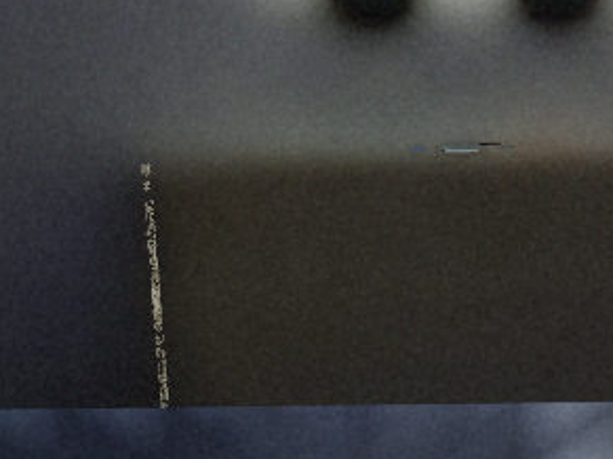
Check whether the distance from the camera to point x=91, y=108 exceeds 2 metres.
yes
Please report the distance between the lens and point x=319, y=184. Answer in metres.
4.40
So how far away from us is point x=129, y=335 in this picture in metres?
4.68
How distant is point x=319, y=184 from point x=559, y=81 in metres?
0.56
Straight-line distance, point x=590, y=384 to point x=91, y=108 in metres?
1.34
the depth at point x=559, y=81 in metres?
4.22
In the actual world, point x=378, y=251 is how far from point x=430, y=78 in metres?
0.47
